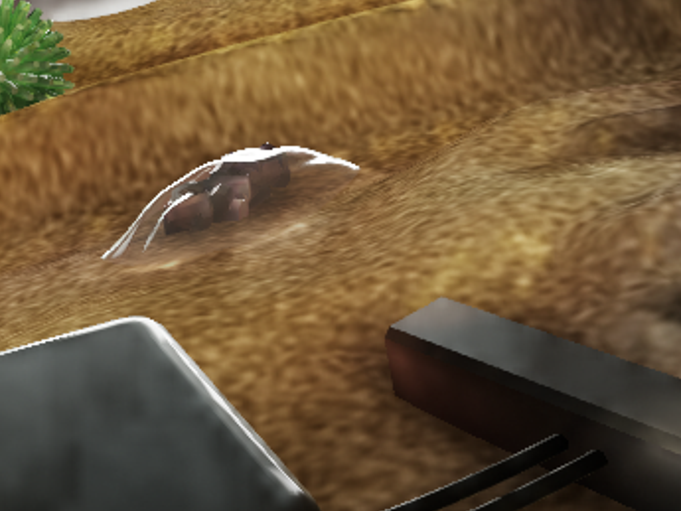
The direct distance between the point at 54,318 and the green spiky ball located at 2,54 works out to 4.6 inches.
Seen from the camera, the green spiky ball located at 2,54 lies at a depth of 12.9 inches.
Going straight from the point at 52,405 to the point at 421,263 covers 2.9 inches.
